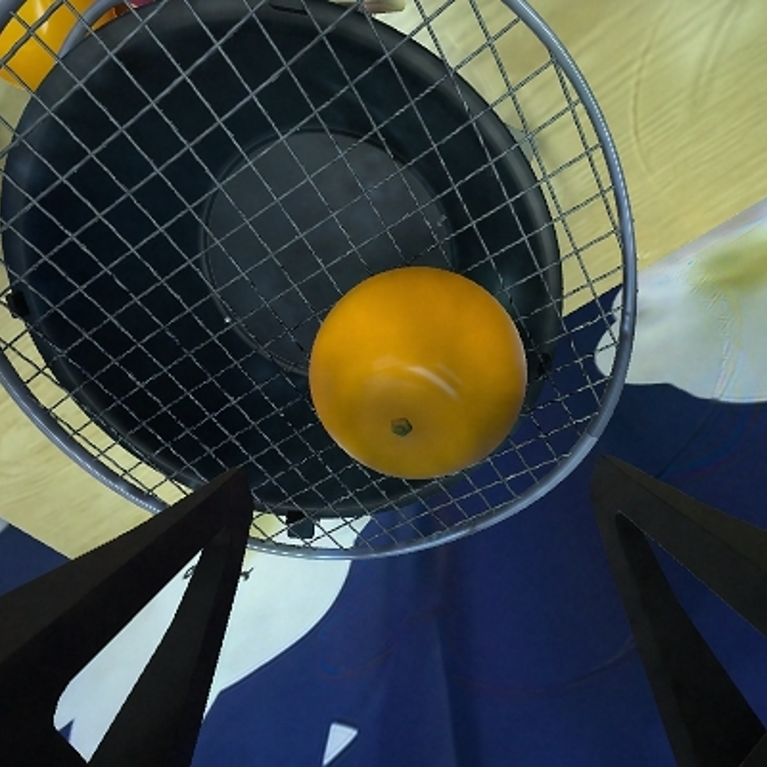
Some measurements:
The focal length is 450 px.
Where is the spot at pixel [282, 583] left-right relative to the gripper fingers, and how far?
0.11 metres to the left
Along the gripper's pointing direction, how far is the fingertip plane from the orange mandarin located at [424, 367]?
roughly 0.02 metres
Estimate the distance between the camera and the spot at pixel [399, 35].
roughly 0.14 metres
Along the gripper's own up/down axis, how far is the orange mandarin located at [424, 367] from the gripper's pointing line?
0.02 metres up
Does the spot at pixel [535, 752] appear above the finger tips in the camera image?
no
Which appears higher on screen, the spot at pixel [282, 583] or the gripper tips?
the gripper tips
